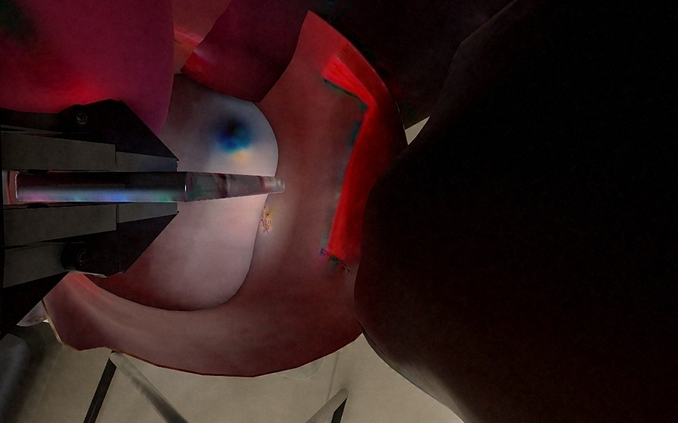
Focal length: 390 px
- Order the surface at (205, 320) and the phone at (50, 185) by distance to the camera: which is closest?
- The phone at (50, 185).
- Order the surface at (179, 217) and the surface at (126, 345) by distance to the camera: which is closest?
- The surface at (126, 345).
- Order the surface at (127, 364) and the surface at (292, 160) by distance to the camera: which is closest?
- The surface at (292, 160).
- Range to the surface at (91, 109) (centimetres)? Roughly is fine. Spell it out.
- Eleven centimetres.
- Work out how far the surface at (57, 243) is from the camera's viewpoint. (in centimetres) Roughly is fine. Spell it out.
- Eleven centimetres.
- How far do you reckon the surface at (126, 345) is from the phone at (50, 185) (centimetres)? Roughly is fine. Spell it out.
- Thirteen centimetres.
